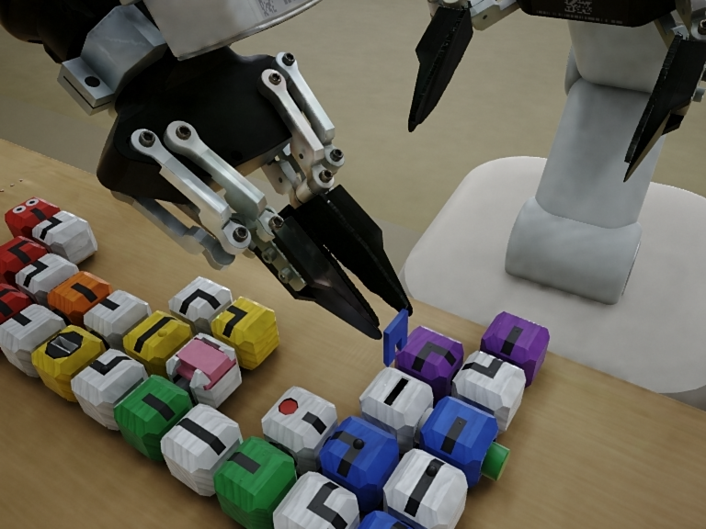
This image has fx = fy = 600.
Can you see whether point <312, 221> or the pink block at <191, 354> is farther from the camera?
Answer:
pink block at <191, 354>
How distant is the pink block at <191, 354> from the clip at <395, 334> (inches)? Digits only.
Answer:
4.3
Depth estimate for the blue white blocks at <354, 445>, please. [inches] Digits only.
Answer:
9.9
